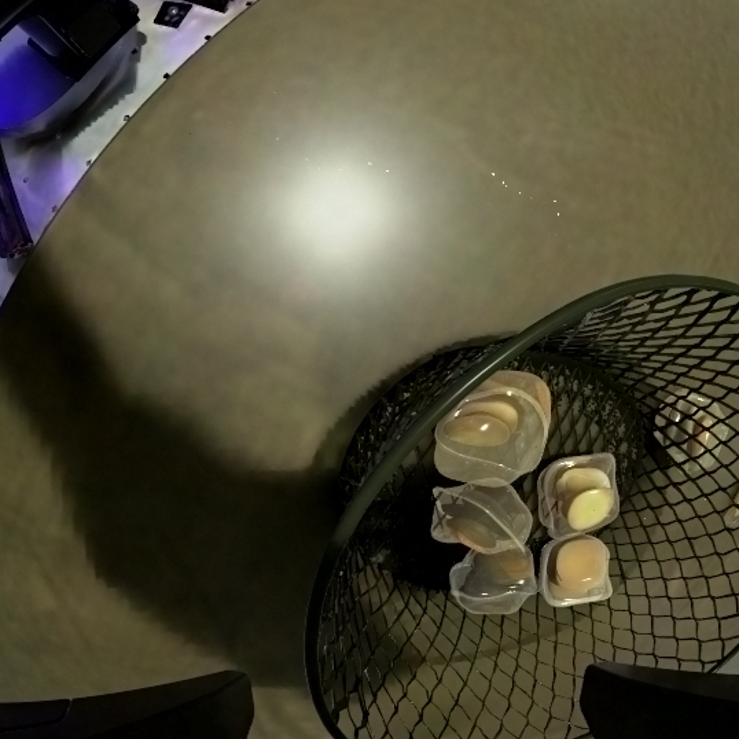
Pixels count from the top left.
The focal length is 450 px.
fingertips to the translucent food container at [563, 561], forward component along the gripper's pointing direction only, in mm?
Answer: 125 millimeters
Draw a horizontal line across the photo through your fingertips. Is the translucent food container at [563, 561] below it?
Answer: no
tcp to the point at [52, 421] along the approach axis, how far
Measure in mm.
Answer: 94 millimeters
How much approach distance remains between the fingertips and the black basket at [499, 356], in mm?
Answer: 8 millimeters
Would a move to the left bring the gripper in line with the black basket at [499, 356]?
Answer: no
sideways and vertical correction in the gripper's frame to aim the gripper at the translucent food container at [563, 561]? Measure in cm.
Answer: right by 7.6 centimeters, down by 2.1 centimeters
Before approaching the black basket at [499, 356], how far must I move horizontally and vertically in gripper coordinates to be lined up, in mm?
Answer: right by 14 millimeters, up by 61 millimeters
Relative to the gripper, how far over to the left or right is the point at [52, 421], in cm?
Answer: left by 15.9 centimeters
